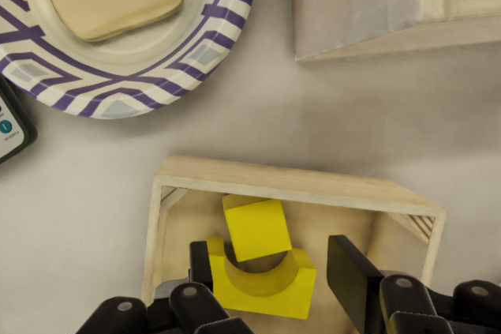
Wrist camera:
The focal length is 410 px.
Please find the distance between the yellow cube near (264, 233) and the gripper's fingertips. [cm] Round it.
5 centimetres.

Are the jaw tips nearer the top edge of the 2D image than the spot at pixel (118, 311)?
Yes.

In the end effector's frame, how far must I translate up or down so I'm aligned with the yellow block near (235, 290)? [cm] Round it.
Down by 4 centimetres.

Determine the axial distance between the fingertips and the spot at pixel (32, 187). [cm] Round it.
9 centimetres.

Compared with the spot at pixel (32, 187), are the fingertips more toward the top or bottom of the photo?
Bottom.

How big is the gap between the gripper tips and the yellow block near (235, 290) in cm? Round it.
6 centimetres.

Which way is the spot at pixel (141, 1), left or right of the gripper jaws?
Left.

